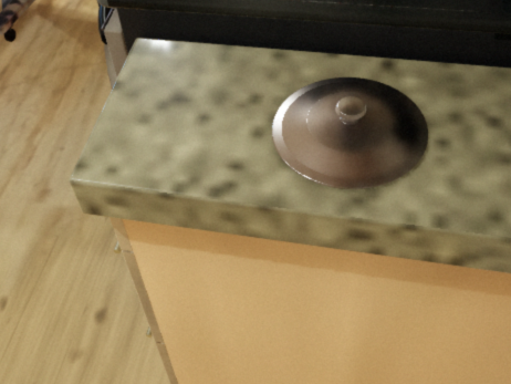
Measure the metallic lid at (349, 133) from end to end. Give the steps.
Physical size ≈ 18.1 cm
Opposite edges: (272, 133), (427, 133)
Apparent size = 427 − 272 = 155 px
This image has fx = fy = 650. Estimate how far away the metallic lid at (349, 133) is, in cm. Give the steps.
Distance = focal length × physical size ÷ apparent size = 650 × 18.1 ÷ 155 = 75.9 cm
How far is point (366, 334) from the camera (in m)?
0.944
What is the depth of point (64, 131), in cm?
204.0
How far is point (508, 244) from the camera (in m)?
0.680
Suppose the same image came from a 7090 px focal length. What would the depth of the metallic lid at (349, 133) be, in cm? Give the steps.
Distance = focal length × physical size ÷ apparent size = 7090 × 18.1 ÷ 155 = 827.9 cm
